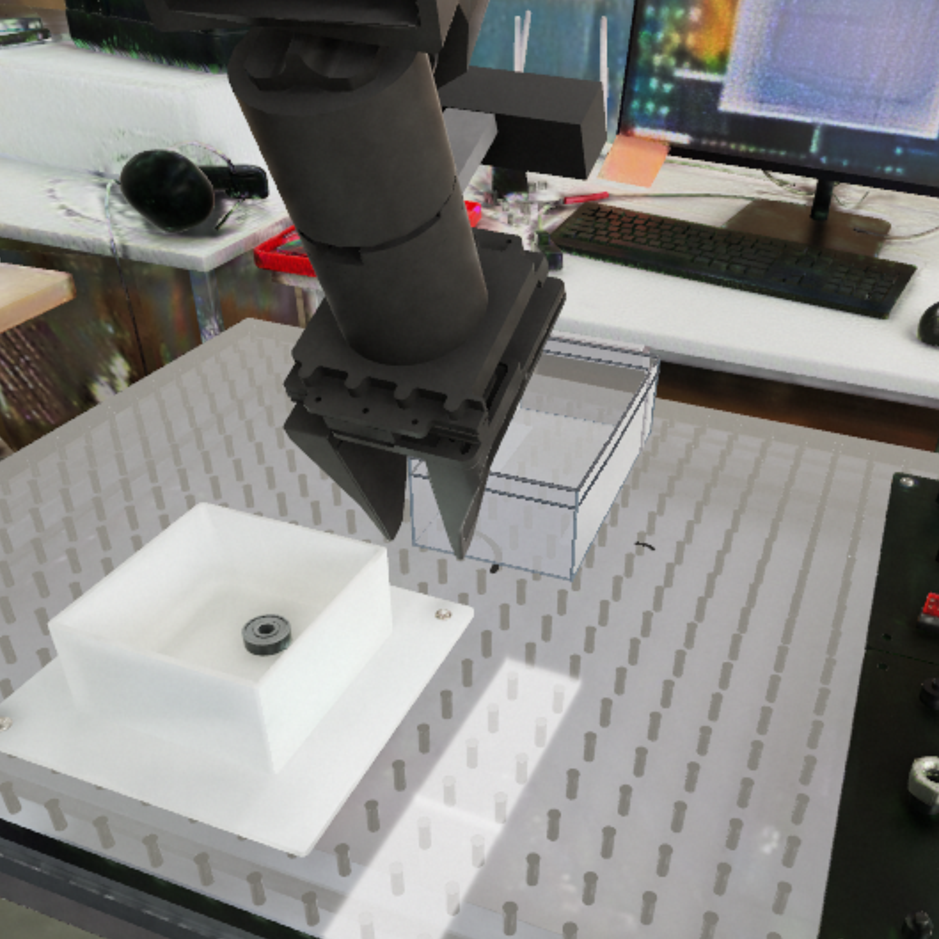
the white container @ column 368, row 648 real width = 15 cm
